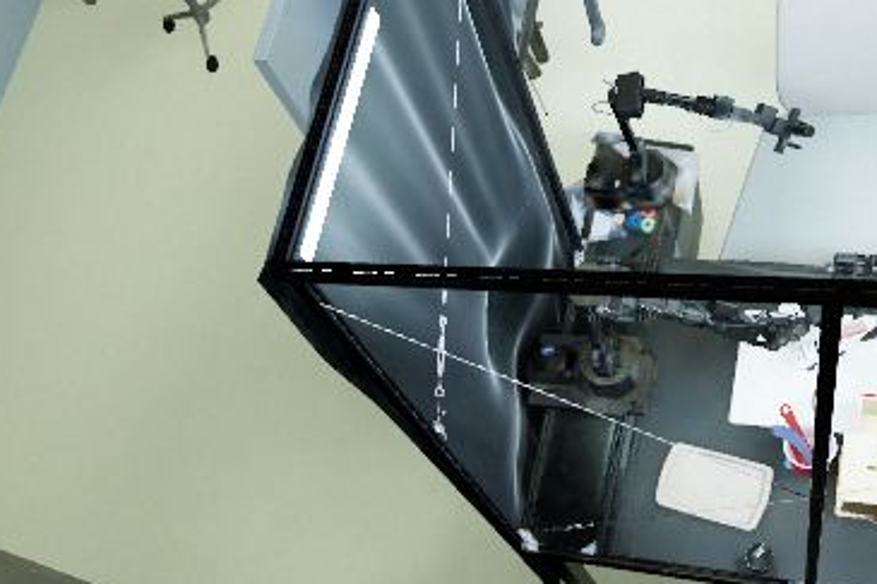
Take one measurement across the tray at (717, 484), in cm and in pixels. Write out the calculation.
Physical size ≈ 15.3 cm
Opposite edges: (705, 519), (723, 454)
Size in the image = √((723 - 705)² + (519 - 454)²) = 67 px
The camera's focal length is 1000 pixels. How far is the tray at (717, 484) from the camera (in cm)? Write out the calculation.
Depth = focal length × physical size / size in the image = 1000 × 15.3 / 67 = 228.4 cm
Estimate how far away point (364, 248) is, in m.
1.426
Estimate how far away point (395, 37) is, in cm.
148.1
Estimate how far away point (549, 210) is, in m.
2.244
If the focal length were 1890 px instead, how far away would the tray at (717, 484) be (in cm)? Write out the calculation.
Depth = focal length × physical size / size in the image = 1890 × 15.3 / 67 = 431.6 cm
